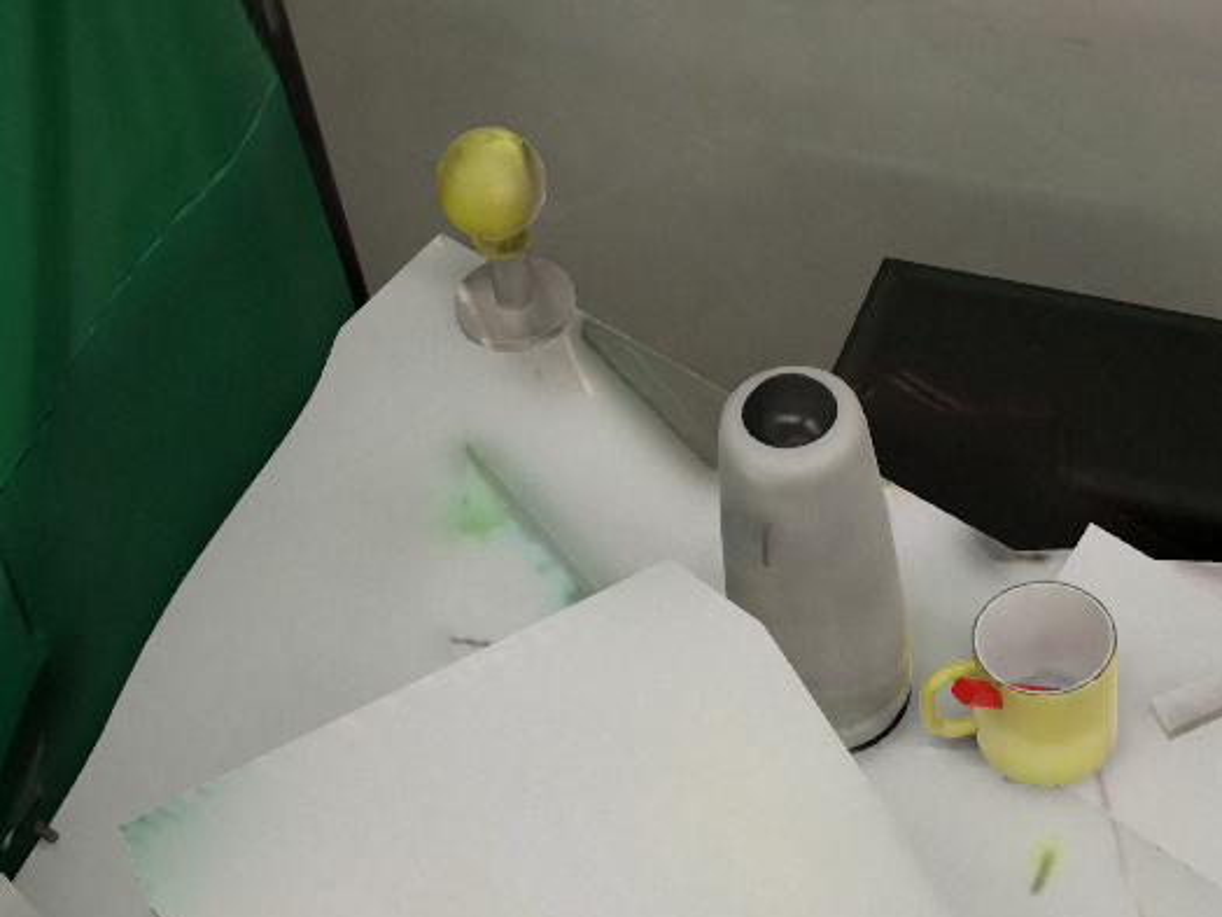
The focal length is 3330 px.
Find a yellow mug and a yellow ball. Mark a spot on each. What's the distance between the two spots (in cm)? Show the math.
Yellow mug: pixel (1069, 617), depth ≈ 192.1 cm
Yellow ball: pixel (502, 206), depth ≈ 209.0 cm
Difference in the image plane ≈ 42.1 cm
Depth difference = 209.0 - 192.1 = 16.9 cm
Straight-line distance = sqrt(difference in the image plane^2 + depth difference^2) = sqrt(42.1^2 + 16.9^2) = 45.4 cm
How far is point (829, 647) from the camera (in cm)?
186.5
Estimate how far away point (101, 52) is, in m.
1.85
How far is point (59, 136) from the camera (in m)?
1.82
